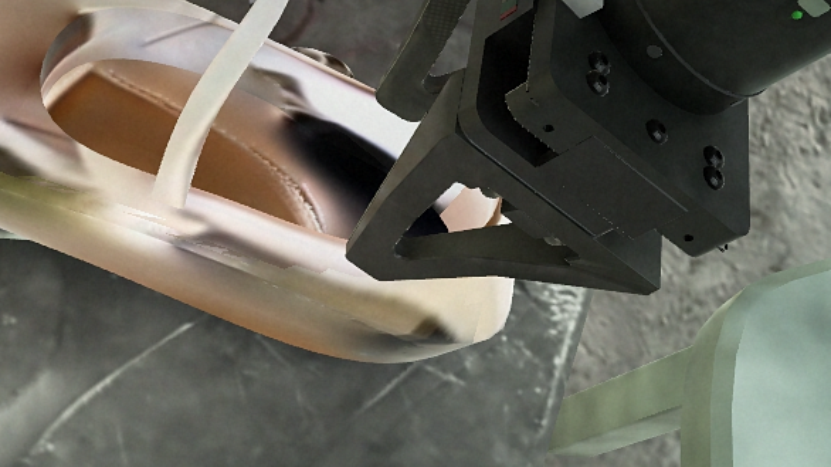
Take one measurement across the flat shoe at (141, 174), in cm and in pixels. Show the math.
True span ≈ 9.2 cm
Endpoints: (103, 268), (208, 10)
Span in pixels = sqrt((208 - 103)^2 + (268 - 10)^2) = 279 px
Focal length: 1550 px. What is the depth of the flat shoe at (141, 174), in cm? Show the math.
Depth = focal length * true span / span in pixels = 1550 * 9.2 / 279 = 51.1 cm
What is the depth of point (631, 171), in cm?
33.1
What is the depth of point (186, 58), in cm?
54.0
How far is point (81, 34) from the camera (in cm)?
52.2
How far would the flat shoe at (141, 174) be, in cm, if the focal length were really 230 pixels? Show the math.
Depth = focal length * true span / span in pixels = 230 * 9.2 / 279 = 7.6 cm
